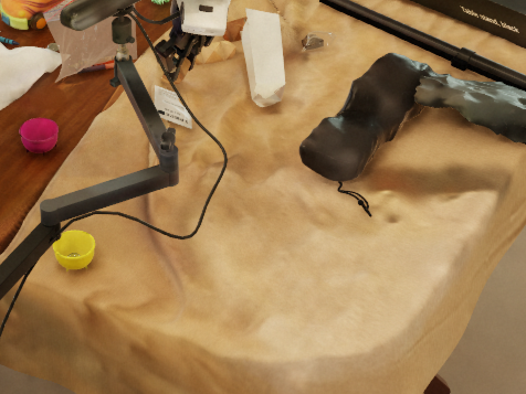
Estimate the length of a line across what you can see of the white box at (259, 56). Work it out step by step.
Actual size ≈ 5.9 cm
Edges: (245, 58), (282, 54)
Size in pixels = √((282 - 245)² + (58 - 54)²) = 37 px
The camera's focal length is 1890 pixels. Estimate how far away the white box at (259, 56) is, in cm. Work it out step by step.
Depth = focal length × actual size / size in pixels = 1890 × 5.9 / 37 = 301.4 cm
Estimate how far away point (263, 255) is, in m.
2.66
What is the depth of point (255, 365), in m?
2.51
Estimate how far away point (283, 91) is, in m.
2.91
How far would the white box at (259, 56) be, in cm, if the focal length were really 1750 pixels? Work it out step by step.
Depth = focal length × actual size / size in pixels = 1750 × 5.9 / 37 = 279.1 cm
